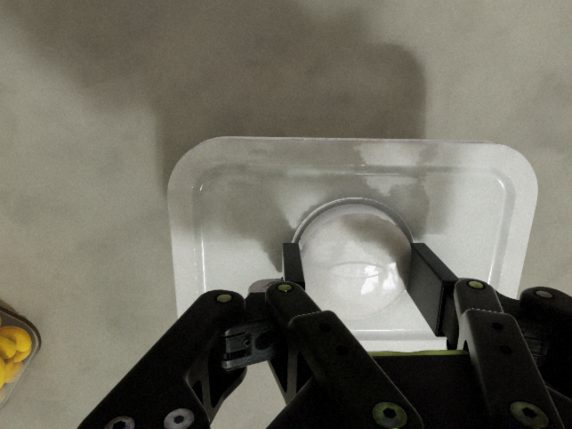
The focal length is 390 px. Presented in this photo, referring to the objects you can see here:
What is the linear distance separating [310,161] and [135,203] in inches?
5.94

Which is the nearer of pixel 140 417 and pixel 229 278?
pixel 140 417

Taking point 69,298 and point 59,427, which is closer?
point 69,298

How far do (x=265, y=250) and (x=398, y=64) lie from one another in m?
0.149

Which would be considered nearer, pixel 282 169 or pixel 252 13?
pixel 282 169

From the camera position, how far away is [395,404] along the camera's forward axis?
0.070m

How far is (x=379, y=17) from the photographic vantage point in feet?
0.756

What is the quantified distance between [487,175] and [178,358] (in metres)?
0.143

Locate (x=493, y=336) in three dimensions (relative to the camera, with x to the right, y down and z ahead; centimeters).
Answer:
(4.8, 2.8, 9.0)

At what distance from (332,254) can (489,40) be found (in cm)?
17.9

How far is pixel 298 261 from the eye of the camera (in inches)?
5.73

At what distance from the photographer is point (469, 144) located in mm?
159

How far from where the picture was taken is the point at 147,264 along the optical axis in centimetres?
27.5

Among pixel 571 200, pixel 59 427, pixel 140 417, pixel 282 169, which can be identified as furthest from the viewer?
pixel 59 427

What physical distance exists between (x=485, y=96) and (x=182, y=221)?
0.668 ft

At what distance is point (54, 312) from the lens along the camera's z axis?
0.936ft

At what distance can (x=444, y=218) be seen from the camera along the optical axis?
170mm

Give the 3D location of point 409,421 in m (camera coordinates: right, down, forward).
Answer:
(0.021, 0.035, 0.066)

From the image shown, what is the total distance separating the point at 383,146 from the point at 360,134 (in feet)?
0.314

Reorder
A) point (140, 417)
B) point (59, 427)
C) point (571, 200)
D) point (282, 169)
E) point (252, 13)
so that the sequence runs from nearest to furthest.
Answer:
point (140, 417) < point (282, 169) < point (252, 13) < point (571, 200) < point (59, 427)

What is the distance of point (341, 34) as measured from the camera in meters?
0.233

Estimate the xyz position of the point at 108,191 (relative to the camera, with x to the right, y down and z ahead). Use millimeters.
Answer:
(-117, -15, 260)

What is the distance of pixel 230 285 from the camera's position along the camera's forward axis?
0.587 feet
